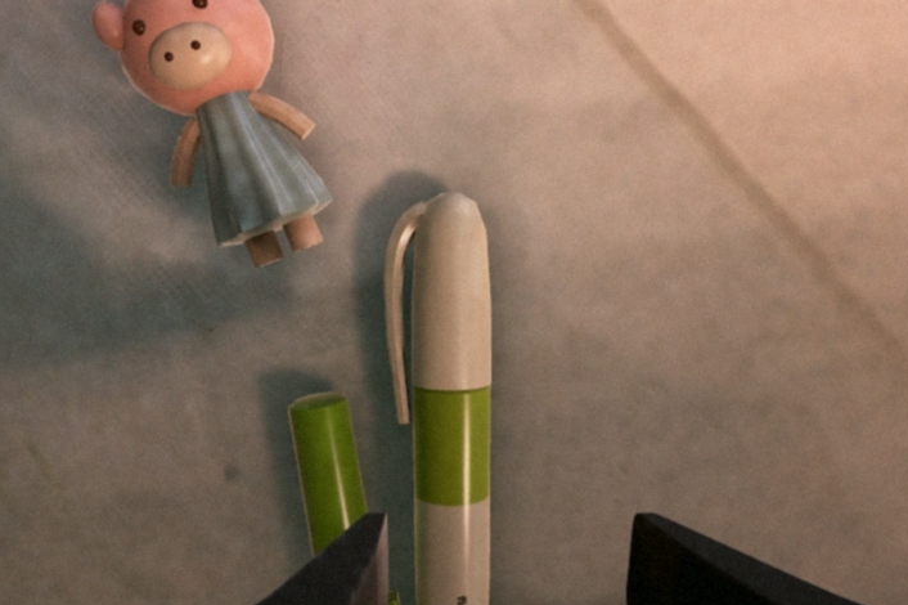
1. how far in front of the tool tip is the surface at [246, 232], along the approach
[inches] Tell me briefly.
Approx. 2 inches.
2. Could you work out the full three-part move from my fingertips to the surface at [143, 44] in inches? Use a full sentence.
It's 2 inches to the left, 3 inches up and 2 inches forward.
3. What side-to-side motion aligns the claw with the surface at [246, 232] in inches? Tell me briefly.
Estimate: 2 inches to the left.
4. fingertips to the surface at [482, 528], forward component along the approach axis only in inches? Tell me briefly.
That'd be 2 inches.
